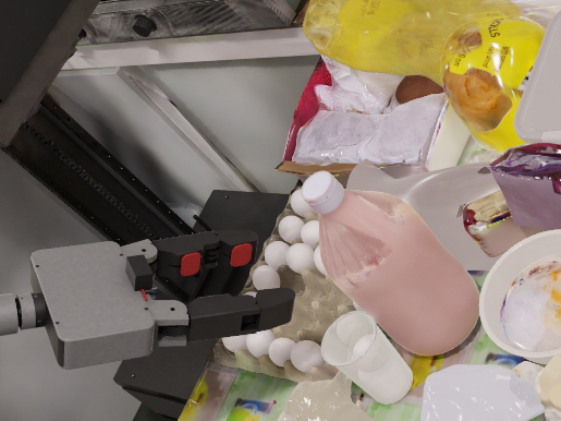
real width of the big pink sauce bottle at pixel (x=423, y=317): 0.13m
